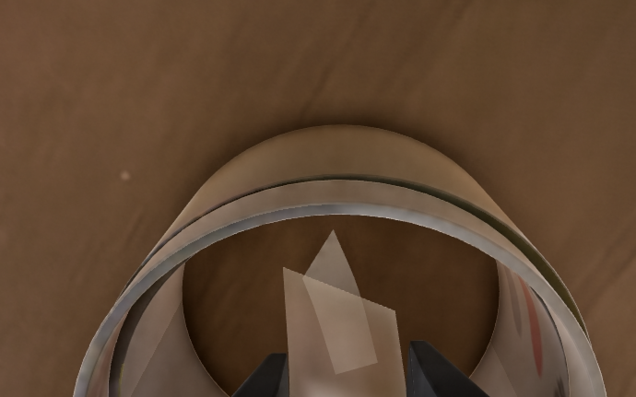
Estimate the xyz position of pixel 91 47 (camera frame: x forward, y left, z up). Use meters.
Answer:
(0.146, 0.051, 0.034)

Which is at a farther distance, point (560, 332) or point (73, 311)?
point (73, 311)

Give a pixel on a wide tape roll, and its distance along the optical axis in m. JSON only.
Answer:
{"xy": [397, 157], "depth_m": 0.120}

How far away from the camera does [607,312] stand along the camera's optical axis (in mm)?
161

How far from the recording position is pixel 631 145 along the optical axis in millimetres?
150

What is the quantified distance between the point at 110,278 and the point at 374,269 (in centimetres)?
6.6

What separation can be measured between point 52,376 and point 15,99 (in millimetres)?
72

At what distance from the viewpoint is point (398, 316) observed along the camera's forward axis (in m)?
0.162

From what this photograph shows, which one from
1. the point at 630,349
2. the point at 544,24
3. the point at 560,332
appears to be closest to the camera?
the point at 560,332

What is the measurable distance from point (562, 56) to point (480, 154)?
0.028 metres

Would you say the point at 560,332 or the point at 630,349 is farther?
the point at 630,349

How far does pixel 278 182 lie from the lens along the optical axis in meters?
0.102

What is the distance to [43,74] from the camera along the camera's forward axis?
148 millimetres

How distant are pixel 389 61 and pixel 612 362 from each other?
0.097 metres

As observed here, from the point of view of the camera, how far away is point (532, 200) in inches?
6.05

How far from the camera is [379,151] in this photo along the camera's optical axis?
12.1 centimetres

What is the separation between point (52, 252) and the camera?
160 millimetres

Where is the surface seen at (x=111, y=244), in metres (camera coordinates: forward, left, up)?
(0.159, 0.051, -0.011)
